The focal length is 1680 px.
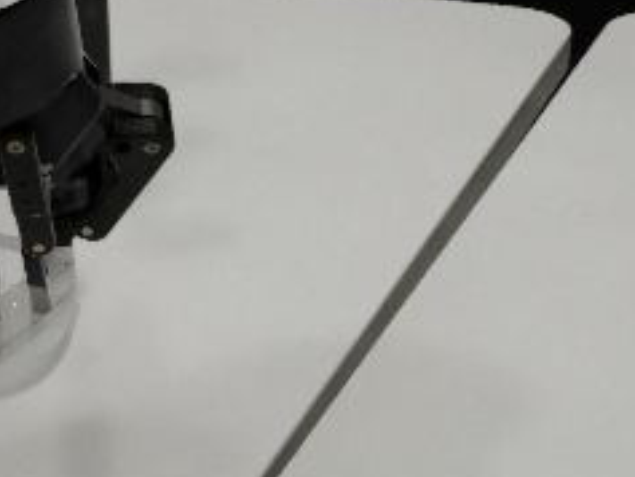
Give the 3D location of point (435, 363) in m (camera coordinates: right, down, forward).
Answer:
(0.052, 0.055, 0.765)

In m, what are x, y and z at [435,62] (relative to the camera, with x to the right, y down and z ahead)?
(0.078, -0.117, 1.133)

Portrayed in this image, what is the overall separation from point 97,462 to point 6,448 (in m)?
0.040

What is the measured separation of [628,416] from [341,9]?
576 mm

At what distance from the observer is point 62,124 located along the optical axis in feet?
1.826

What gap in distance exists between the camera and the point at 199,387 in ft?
2.433

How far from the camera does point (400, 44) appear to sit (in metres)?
1.168

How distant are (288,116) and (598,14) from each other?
0.528 meters

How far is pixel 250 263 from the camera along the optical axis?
853mm

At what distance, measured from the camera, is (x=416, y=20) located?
1.217 meters

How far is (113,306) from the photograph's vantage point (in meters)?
0.808

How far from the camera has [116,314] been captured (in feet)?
2.628

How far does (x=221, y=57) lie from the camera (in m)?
1.140

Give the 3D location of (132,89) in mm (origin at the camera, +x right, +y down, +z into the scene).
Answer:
(-64, -51, 576)

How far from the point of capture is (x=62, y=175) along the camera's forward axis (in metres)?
0.931
